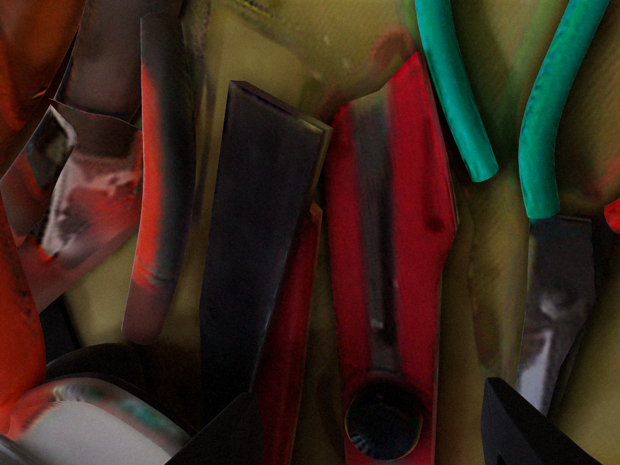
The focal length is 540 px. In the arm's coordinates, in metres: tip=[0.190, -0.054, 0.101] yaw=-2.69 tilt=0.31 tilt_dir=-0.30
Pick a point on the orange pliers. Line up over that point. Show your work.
Orange pliers: pixel (161, 164)
Going straight down, the gripper lands at: (413, 311)
Offset right in the image ≈ -0.064 m
Offset up in the image ≈ 0.044 m
Image right, in the arm's axes = (cos(yaw), sin(yaw)) = (cos(-2.69), sin(-2.69)) = (-0.900, -0.436)
Image up, in the arm's axes = (-sin(yaw), cos(yaw)) = (0.436, -0.900)
Move = offset right × image right + offset up × image up = -0.064 × (-0.900, -0.436) + 0.044 × (0.436, -0.900) = (0.077, -0.012) m
Target = tip + move = (0.190, -0.054) + (0.077, -0.012) = (0.267, -0.066) m
Distance to move = √(0.077² + (-0.012)²) = 0.078 m
Lined up before the move (within 0.02 m)? 0.078 ≥ 0.02, so no
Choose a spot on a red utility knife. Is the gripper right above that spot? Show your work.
Red utility knife: pixel (387, 428)
Going straight down, the gripper lands at: (413, 311)
Offset right in the image ≈ -0.006 m
Offset up in the image ≈ -0.036 m
Image right, in the arm's axes = (cos(yaw), sin(yaw)) = (cos(-2.69), sin(-2.69)) = (-0.900, -0.436)
Image up, in the arm's axes = (-sin(yaw), cos(yaw)) = (0.436, -0.900)
Move = offset right × image right + offset up × image up = -0.006 × (-0.900, -0.436) + (-0.036) × (0.436, -0.900) = (-0.010, 0.035) m
Target = tip + move = (0.190, -0.054) + (-0.010, 0.035) = (0.180, -0.019) m
Distance to move = √((-0.010)² + 0.035²) = 0.036 m
Lined up (within 0.02 m)? 0.036 ≥ 0.02, so no
